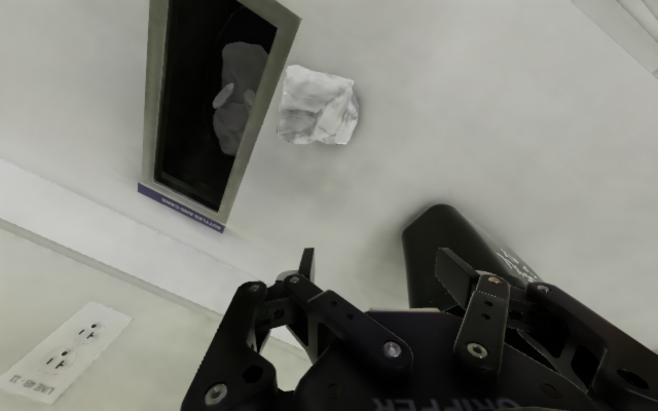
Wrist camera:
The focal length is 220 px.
what's the real distance point (332,63) to the crumpled white paper at pixel (321,95)
[inches] Roughly 3.1 inches in a straight line.
From the camera's point of view, which is nearer: the crumpled white paper at pixel (321,95) or point (569,264)? The crumpled white paper at pixel (321,95) is the nearer one.
Tell me the distance between the camera and point (333,156). [inches] The camera is 12.6 inches from point (333,156).
Tell me the distance from the viewpoint to point (343,155). [inches] The camera is 12.5 inches from point (343,155).
